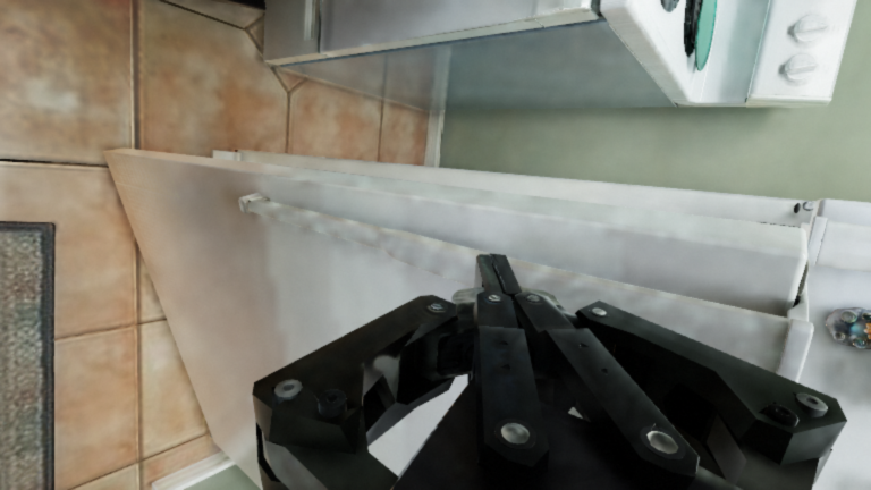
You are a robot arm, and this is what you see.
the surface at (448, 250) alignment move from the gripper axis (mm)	10 left, 28 down
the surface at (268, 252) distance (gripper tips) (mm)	412
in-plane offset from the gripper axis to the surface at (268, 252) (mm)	220 left, 120 down
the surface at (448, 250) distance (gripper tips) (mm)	104
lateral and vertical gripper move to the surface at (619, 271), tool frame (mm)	87 right, 27 down
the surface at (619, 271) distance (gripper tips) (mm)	109
